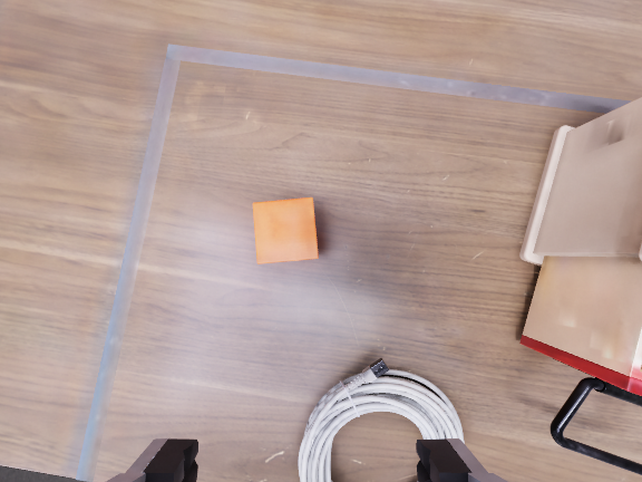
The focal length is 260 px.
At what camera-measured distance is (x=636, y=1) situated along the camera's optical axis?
30.4 cm

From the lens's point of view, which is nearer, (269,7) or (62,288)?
(62,288)

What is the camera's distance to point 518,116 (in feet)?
0.962

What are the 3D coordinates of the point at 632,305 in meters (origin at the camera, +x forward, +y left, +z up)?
(0.195, -0.216, -0.044)

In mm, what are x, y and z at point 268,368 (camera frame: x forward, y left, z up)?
(272, 56, -131)

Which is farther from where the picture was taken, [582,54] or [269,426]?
[582,54]

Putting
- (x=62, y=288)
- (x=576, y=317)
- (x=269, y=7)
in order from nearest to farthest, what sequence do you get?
(x=576, y=317) → (x=62, y=288) → (x=269, y=7)

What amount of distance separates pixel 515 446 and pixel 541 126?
333 millimetres

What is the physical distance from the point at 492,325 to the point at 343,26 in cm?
36.1

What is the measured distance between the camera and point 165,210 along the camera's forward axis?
0.275 m

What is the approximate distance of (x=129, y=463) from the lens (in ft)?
0.864

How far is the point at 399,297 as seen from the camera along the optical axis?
0.280 metres

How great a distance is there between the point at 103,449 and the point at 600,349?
45.0cm

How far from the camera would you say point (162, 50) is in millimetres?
282

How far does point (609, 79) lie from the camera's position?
0.299m

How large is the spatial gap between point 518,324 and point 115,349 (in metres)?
0.419

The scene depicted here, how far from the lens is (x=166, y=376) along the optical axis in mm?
268
